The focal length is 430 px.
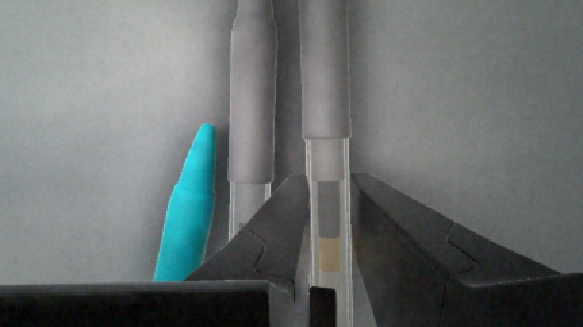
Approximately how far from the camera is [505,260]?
6.2cm

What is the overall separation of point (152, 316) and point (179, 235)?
0.242 ft

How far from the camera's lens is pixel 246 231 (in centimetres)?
7.2

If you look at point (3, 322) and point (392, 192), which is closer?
point (3, 322)

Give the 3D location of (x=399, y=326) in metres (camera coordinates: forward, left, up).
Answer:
(0.077, -0.019, -0.028)

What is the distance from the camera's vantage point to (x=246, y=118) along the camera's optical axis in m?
0.104

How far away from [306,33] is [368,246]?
0.165 feet

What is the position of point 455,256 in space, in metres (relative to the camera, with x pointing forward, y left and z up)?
(0.063, -0.023, -0.013)

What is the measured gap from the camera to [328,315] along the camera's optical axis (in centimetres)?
10.0

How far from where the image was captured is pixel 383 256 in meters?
0.082

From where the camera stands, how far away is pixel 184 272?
10.7cm

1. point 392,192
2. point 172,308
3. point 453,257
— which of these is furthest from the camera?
point 392,192

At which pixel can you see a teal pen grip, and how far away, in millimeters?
(180, 264), 106 millimeters

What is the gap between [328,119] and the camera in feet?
0.327

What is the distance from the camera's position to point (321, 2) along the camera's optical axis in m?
0.098

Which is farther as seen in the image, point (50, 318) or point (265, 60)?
point (265, 60)

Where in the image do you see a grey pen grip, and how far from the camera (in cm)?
(326, 96), 9.9 cm

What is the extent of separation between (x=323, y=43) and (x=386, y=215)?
4.3 cm
